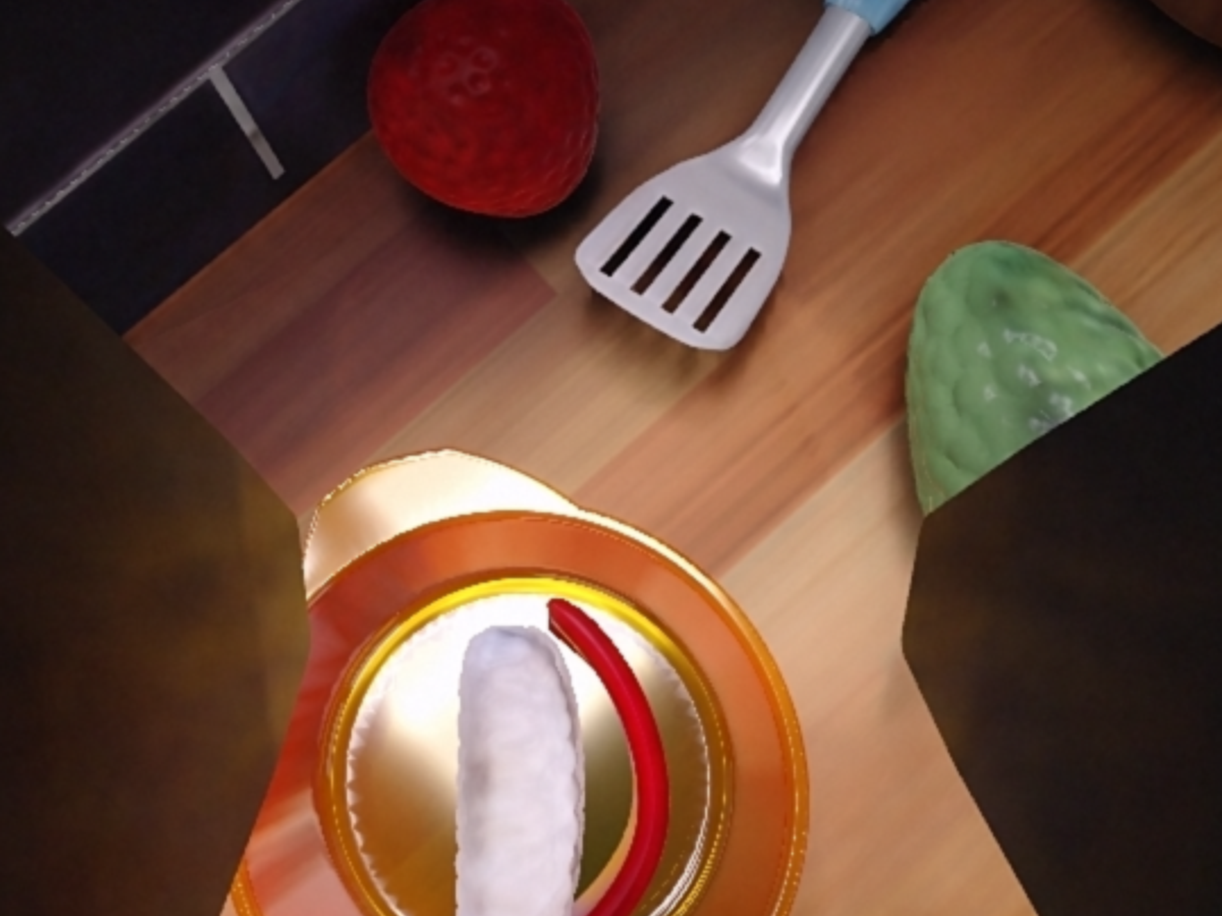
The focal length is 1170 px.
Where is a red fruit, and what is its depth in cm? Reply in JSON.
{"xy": [484, 85], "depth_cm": 18.3}
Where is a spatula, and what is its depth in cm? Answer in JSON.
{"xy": [758, 173], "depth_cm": 21.7}
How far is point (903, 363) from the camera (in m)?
0.213
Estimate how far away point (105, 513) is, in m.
0.050
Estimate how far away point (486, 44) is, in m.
0.183
